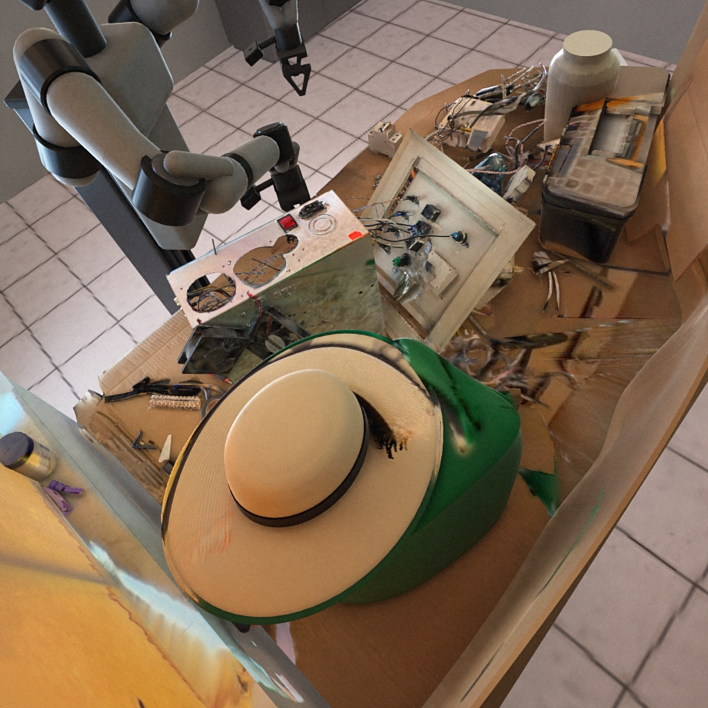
Question: From where the camera sits, does the black toolbox at pixel (592, 175) lie nearer than point (178, 260)?
Answer: yes

Question: How much distance lies between the straw hat at pixel (297, 431) and the metal case at pixel (341, 271), point to point, in millimeters?
Answer: 386

Question: The cream framed panel at pixel (438, 231) is how far from the camera, in millimeters?
Answer: 992

Question: Check which of the straw hat at pixel (297, 431) and the metal case at pixel (341, 271) is farther from the camera.
Answer: metal case

